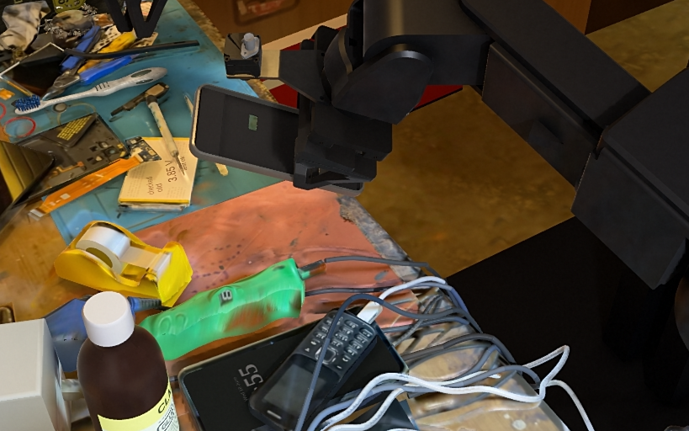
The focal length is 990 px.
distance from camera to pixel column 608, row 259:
1.646 meters
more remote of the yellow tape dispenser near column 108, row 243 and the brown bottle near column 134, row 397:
the yellow tape dispenser
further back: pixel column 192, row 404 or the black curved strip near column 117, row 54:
the black curved strip near column 117, row 54
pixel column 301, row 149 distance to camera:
0.744 meters
